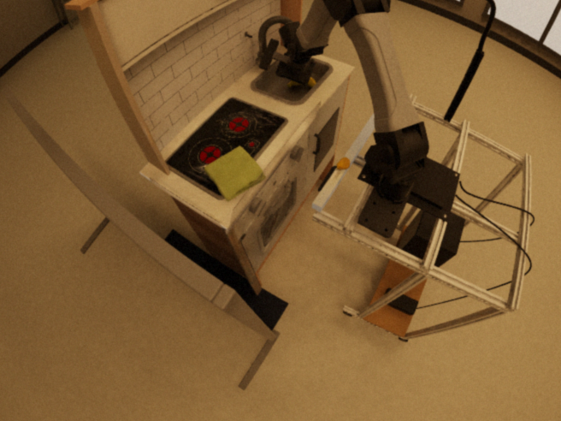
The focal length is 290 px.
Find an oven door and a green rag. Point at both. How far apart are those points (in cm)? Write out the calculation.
Oven door: pixel (260, 232), depth ≈ 79.6 cm
Green rag: pixel (222, 171), depth ≈ 62.5 cm
Offset in the image plane ≈ 17.0 cm
Depth offset = 79.6 − 62.5 = 17.1 cm
Straight-line distance = √(offset in the image plane² + depth offset²) = √(17.0² + 17.1²) = 24.1 cm
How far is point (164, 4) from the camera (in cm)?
40.4
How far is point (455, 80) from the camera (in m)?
2.090
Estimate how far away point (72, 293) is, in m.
1.022
